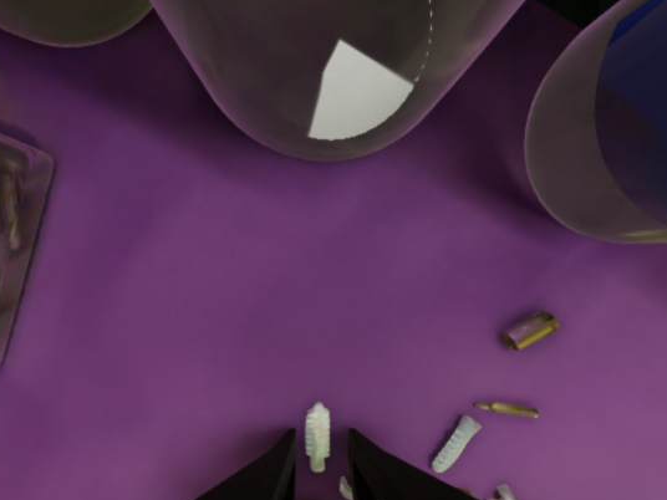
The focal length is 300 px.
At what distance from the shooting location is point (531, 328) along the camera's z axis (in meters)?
0.133

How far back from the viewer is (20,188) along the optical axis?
0.118 meters

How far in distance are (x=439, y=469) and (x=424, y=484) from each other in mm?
77

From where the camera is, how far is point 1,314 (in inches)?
4.41

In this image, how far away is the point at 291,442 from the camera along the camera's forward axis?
104 millimetres

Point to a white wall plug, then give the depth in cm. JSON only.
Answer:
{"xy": [316, 414], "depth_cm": 12.7}

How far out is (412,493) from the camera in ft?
0.219

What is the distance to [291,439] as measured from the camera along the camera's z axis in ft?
0.350

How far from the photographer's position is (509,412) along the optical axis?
137 mm

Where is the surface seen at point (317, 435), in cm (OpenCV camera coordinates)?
(-0.9, 8.8, 12.6)

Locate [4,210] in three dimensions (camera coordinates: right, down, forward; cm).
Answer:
(-14.3, -1.5, 11.7)

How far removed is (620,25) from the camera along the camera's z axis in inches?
4.01
